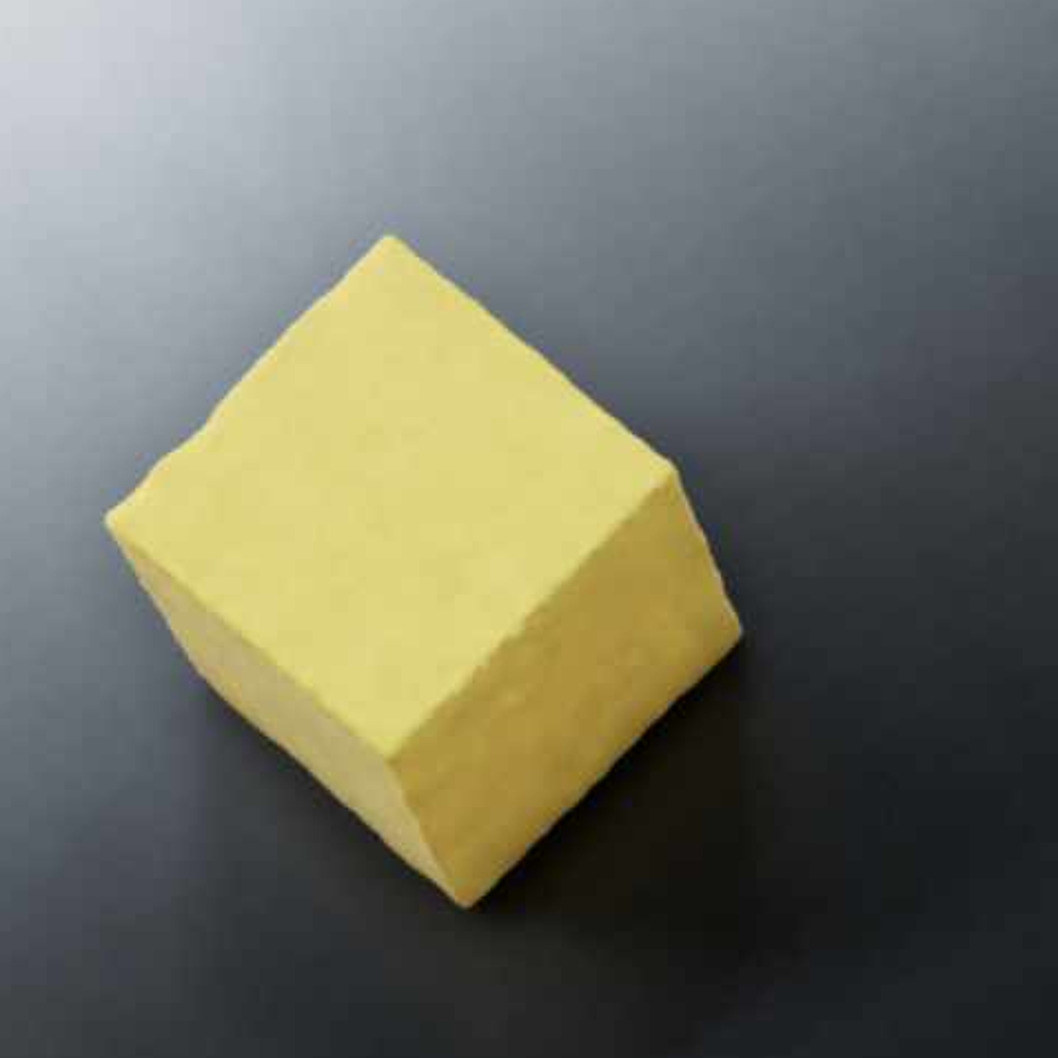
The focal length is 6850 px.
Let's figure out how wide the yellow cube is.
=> 4.7 cm.
